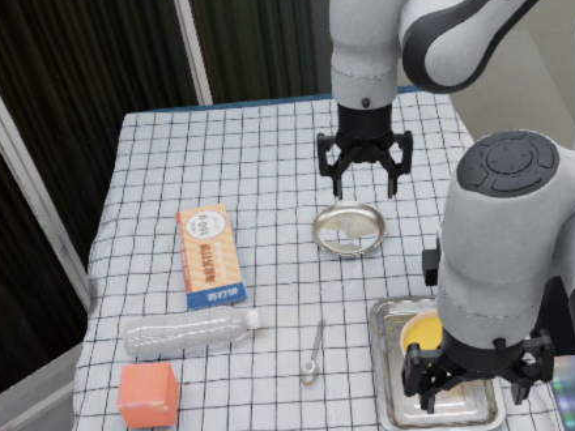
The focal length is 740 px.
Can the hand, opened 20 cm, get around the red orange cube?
yes
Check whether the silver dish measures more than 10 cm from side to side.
yes
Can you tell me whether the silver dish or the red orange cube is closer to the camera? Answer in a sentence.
The closer one is the red orange cube.
